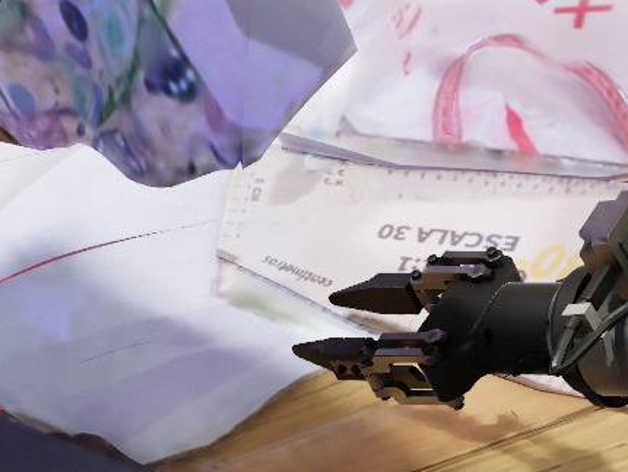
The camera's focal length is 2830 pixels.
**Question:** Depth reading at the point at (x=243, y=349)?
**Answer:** 1.69 meters.

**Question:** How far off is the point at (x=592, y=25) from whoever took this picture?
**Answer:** 1.77 meters.

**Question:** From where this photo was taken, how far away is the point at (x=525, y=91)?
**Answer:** 1.78 meters.

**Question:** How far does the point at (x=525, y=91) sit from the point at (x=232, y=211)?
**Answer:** 0.20 meters.

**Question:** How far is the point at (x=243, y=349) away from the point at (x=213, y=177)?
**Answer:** 0.14 meters.

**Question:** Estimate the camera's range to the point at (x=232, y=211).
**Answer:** 1.76 meters.

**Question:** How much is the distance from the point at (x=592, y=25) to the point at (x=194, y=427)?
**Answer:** 0.36 meters.

